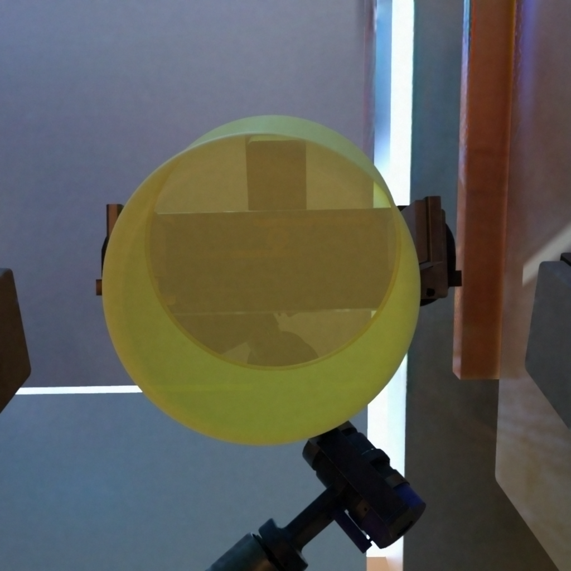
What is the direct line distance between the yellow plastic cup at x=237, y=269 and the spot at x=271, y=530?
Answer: 65.3 cm.
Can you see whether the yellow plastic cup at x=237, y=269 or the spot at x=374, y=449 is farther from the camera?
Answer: The spot at x=374, y=449.
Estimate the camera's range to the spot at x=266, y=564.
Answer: 67.2 cm.
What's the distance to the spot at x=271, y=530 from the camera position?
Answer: 69.4 cm.
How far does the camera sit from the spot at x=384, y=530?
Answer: 66.6 cm.
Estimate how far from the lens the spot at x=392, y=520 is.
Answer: 64.7 cm.
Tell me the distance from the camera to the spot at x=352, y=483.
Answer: 67.9 cm.
